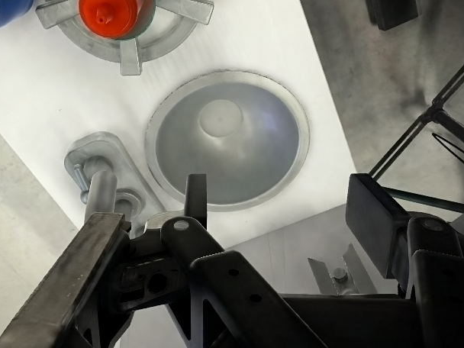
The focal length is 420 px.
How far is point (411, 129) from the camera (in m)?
0.86
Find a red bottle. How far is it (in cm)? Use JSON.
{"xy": [105, 1], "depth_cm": 24.1}
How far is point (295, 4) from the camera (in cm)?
35.7
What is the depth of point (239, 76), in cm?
38.1
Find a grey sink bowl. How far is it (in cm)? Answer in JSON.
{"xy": [265, 151], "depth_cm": 47.0}
